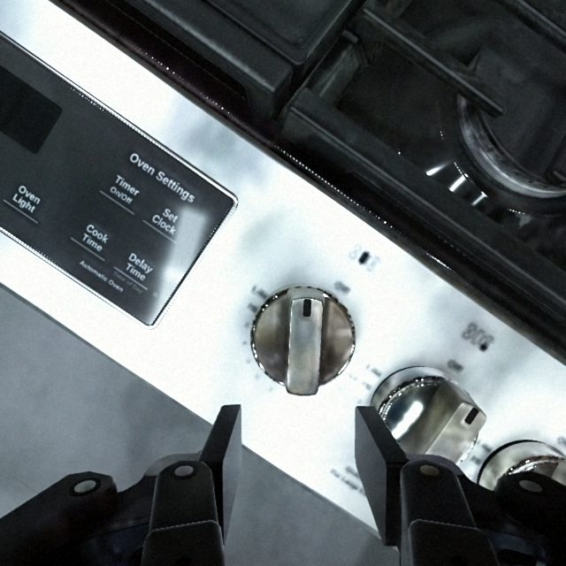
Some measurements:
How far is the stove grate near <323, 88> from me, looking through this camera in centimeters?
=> Approx. 18.6 cm.
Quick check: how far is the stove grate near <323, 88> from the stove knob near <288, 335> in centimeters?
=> Approx. 12.2 cm.
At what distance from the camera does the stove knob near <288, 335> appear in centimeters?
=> Approx. 15.5 cm.
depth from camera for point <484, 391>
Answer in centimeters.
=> Approx. 19.3 cm.
